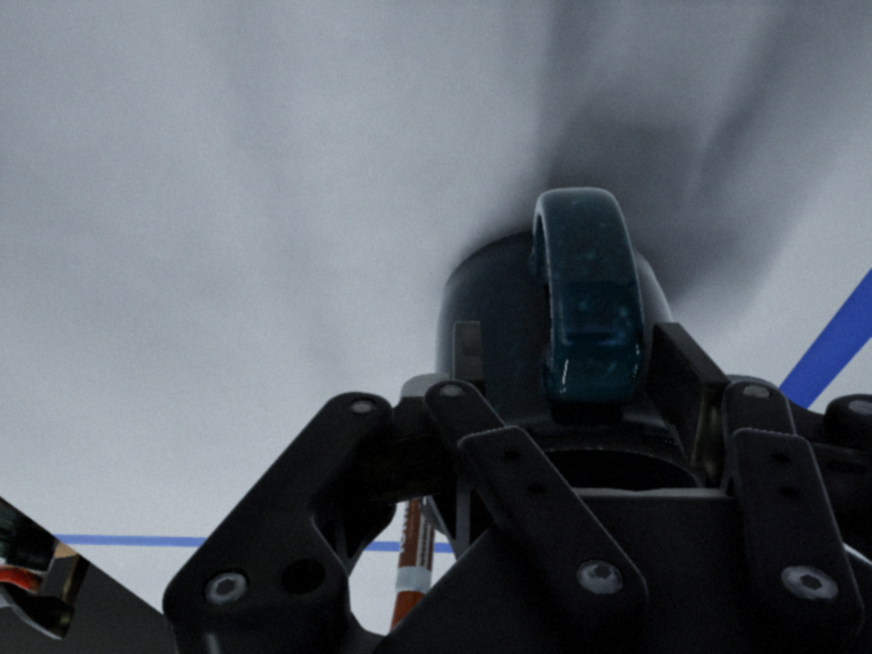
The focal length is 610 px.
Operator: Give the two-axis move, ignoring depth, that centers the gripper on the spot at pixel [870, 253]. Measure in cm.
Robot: right 13.2 cm; up 0.6 cm
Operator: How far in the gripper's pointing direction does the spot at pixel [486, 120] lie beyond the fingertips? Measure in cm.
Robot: 5.0 cm
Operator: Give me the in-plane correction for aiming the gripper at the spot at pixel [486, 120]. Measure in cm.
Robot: left 2.1 cm; up 5.8 cm
